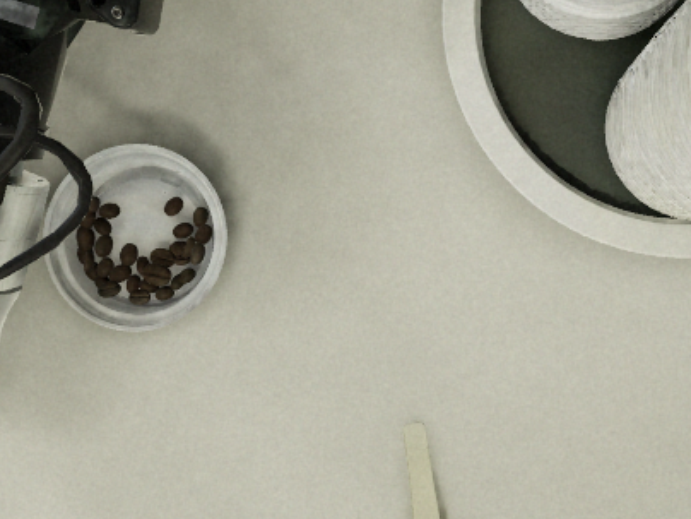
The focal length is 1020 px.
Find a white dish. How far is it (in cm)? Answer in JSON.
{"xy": [142, 218], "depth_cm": 52.6}
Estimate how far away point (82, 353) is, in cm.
52.8
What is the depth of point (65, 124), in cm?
53.4
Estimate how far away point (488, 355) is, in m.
0.52
